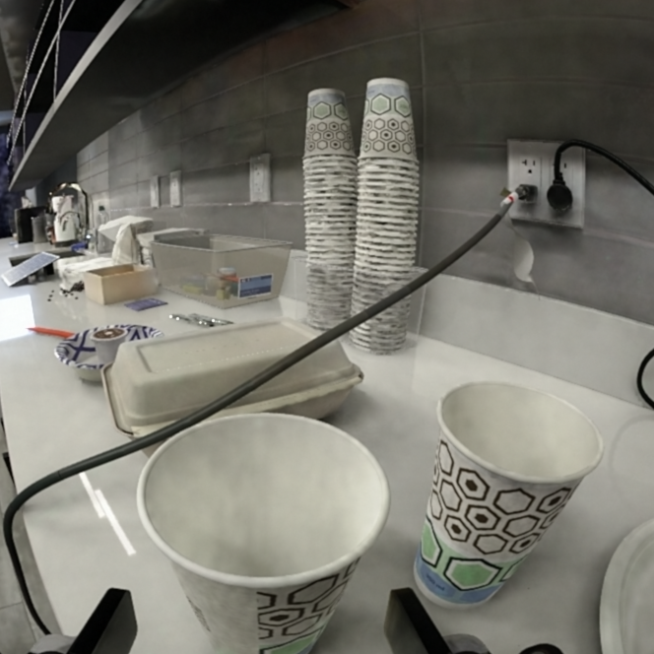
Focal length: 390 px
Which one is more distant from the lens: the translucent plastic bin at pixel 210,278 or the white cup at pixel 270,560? The translucent plastic bin.
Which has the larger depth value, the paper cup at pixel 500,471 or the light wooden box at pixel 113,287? The light wooden box.
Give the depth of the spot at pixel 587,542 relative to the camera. 21.3 centimetres.
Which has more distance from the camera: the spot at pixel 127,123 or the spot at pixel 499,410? The spot at pixel 127,123.
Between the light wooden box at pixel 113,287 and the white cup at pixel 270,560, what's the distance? 72.4 centimetres.
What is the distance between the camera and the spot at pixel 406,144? 47.2 centimetres.
